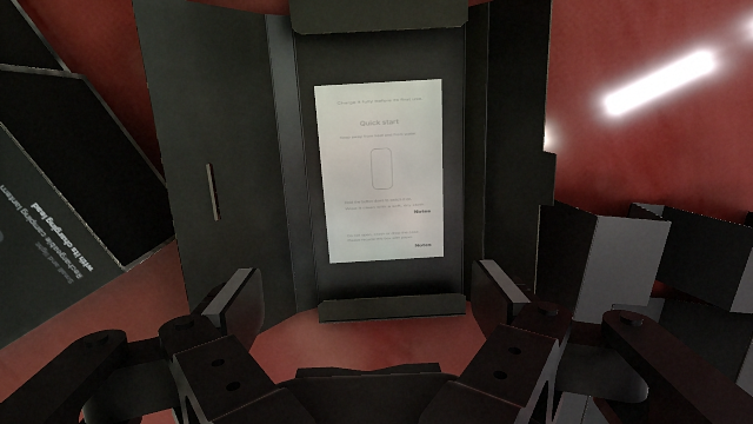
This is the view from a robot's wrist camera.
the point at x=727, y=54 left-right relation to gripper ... right
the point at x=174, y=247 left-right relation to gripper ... left
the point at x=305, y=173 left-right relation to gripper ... left
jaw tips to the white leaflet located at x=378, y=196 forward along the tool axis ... 9 centimetres
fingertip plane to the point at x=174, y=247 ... 9 centimetres
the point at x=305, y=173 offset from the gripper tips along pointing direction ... 9 centimetres
